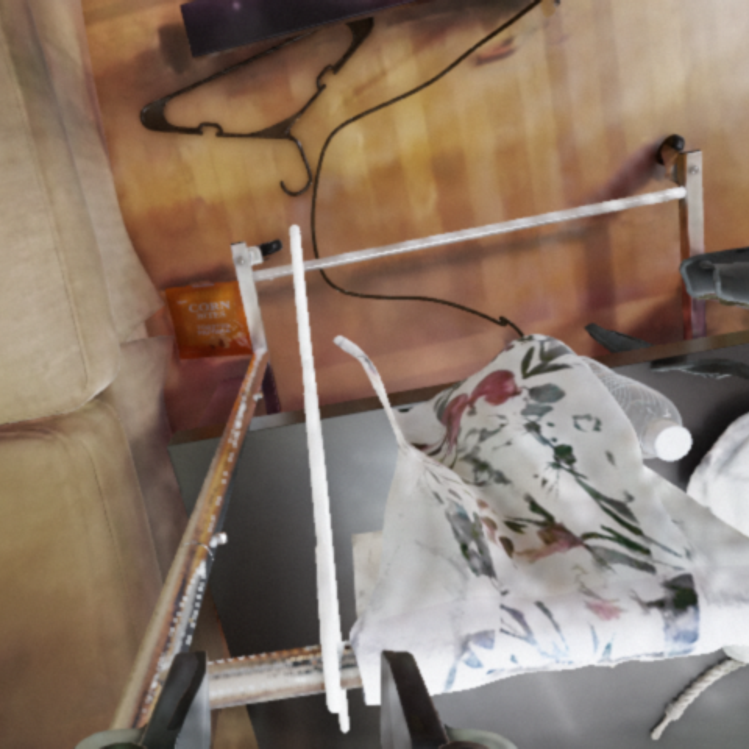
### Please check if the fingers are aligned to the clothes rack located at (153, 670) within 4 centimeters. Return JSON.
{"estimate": false}

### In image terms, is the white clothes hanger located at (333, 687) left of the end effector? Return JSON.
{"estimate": false}

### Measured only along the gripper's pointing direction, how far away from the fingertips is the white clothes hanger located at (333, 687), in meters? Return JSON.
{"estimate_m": 0.134}

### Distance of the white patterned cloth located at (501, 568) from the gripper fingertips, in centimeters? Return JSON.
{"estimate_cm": 21.1}

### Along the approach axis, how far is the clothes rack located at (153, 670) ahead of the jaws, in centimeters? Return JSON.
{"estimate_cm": 15.5}

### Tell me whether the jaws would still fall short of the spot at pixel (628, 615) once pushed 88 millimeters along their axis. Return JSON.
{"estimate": true}

